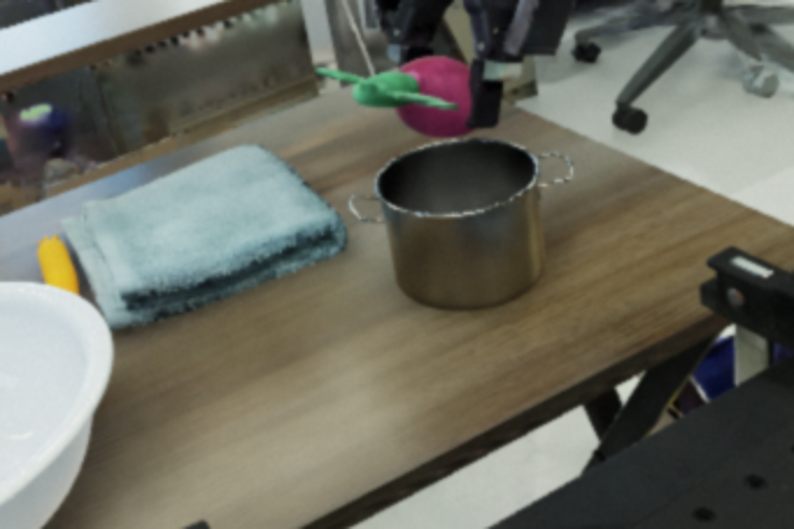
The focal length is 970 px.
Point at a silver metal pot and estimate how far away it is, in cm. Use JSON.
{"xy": [487, 220], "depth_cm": 52.8}
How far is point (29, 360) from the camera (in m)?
0.545
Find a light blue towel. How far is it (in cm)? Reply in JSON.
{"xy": [275, 213], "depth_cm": 66.0}
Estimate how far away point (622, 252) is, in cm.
57.4
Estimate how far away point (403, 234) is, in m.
0.552
